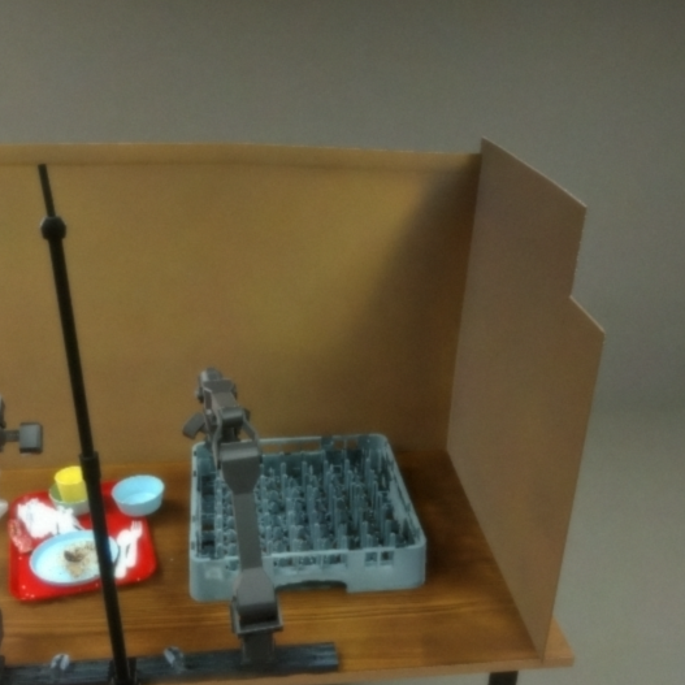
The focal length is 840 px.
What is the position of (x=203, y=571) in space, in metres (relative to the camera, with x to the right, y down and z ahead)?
(-0.281, 0.462, 1.653)

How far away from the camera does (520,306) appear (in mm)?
1701

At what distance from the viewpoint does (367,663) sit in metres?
1.531

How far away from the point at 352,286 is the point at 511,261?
0.451 meters

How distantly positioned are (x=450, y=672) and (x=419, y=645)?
7.8 centimetres

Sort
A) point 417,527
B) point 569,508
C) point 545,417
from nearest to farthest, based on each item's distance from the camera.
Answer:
1. point 569,508
2. point 545,417
3. point 417,527

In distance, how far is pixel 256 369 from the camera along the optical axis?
2132 mm

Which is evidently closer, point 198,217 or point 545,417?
point 545,417

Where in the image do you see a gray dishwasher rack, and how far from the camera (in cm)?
(397, 575), 172.3 cm

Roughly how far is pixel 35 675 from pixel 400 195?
1.298 metres

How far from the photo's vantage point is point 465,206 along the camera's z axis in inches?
80.54

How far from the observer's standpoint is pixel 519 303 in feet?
5.609

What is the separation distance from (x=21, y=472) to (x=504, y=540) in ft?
4.054

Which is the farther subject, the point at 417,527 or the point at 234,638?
the point at 417,527

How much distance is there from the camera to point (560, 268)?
4.876ft

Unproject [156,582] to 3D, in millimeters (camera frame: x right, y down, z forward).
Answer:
(-396, 510, 1731)

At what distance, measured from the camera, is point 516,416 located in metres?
1.710

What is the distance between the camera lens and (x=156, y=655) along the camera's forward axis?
1.507m
